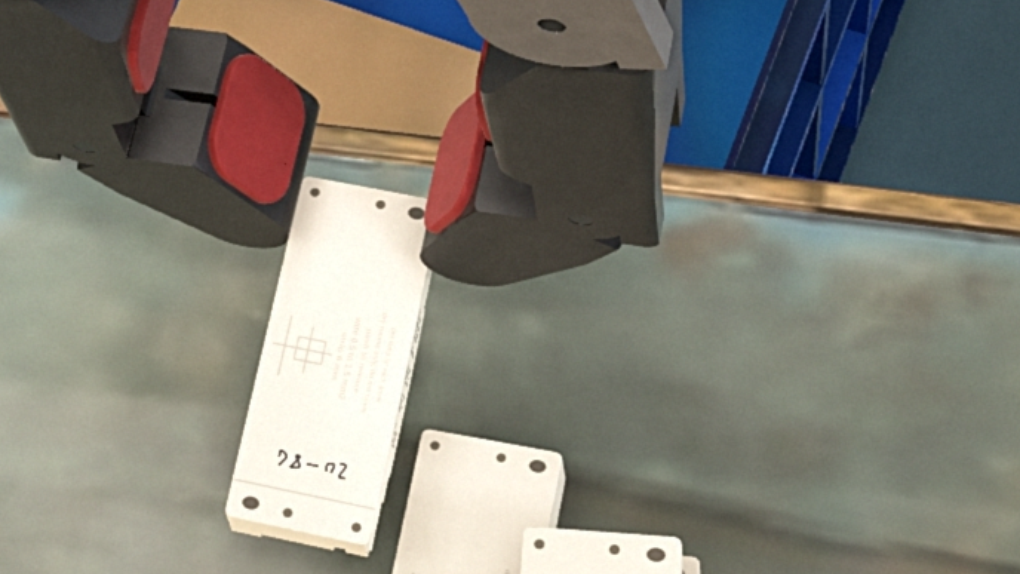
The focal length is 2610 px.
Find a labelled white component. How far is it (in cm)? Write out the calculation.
Position in the image: (304, 457)
Opposite edges: (296, 541), (378, 190)
Span in pixels = sqrt((378 - 296)^2 + (541 - 190)^2) = 360 px
Actual span: about 9.4 cm
Distance = focal length * actual span / span in pixels = 2610 * 9.4 / 360 = 68.2 cm
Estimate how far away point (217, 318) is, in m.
0.73
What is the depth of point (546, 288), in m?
0.71
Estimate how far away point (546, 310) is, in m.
0.71
